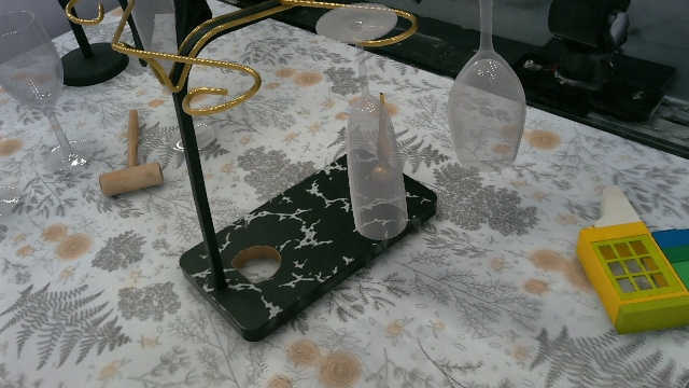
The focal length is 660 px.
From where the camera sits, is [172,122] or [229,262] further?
[172,122]

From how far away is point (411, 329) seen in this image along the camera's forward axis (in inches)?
24.79

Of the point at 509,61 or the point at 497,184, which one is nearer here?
the point at 497,184

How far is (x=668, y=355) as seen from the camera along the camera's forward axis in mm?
582

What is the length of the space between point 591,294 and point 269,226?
33.8cm

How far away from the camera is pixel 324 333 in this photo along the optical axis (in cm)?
63.6

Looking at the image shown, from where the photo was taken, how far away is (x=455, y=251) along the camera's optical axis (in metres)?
0.70

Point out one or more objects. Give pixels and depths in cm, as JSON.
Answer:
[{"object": "wine glass rack", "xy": [332, 248], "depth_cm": 69.2}, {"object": "white tapered toy block", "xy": [615, 206], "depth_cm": 68.1}, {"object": "champagne flute", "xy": [373, 126], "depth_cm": 55.1}, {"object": "wooden mallet", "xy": [141, 172], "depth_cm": 81.3}]

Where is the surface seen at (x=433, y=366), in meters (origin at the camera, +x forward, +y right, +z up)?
(0.596, 0.080, -0.156)

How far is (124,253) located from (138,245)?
18 mm

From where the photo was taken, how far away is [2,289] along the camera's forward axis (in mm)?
723

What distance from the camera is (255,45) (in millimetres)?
1082

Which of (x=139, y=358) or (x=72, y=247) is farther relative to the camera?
(x=72, y=247)

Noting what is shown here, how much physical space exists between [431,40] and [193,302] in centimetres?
58.2

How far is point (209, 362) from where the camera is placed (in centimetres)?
62.4

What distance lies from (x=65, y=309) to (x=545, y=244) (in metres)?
0.51

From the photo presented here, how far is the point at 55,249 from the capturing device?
0.76 m

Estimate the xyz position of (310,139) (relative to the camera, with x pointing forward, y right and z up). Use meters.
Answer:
(0.874, -0.045, 0.072)
